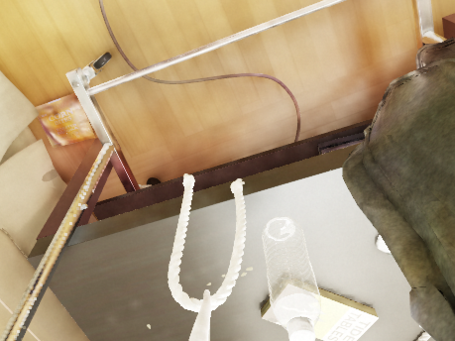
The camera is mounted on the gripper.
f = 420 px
The true width of the clear bottle at pixel (295, 284) is 5.9 cm.
The twisted rope at pixel (175, 260) and the clothes rack at pixel (42, 276) are 23.5 cm apart.
In terms of distance to the camera, between the clothes rack and the twisted rope at pixel (175, 260) the larger belongs to the clothes rack.
